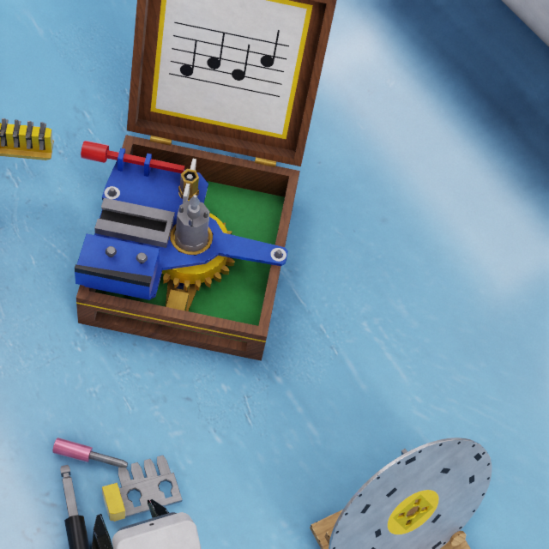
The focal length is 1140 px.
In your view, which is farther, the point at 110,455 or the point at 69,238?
the point at 69,238

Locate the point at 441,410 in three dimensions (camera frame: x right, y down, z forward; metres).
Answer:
(0.133, 0.109, 0.912)

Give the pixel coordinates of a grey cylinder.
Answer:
(188, 227)

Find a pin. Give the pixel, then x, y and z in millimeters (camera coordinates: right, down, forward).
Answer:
(73, 451), at (-150, 132, 849)

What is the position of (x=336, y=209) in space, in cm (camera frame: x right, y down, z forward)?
(5.4, -5.7, 100.0)

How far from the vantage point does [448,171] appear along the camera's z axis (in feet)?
3.397

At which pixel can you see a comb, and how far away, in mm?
[116, 497], 828 mm

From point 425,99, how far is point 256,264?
0.257 metres

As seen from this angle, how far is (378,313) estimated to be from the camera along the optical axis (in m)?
0.951

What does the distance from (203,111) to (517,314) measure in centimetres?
31.5

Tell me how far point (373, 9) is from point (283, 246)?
12.90 inches

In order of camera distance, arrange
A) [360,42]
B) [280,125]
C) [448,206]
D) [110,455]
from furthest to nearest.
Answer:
[360,42], [448,206], [280,125], [110,455]

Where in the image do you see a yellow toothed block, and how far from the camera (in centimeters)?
(38, 146), 90.9 centimeters

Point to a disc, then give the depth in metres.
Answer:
(445, 485), 0.786 metres

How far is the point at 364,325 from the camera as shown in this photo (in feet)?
3.097

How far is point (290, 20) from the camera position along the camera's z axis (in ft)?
2.894

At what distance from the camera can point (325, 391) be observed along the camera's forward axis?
2.984 ft

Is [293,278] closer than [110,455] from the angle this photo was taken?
No

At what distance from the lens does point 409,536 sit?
2.636ft

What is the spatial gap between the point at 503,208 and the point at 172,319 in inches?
13.01

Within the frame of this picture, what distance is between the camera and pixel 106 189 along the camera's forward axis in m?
0.926

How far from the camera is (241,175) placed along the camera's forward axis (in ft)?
3.178
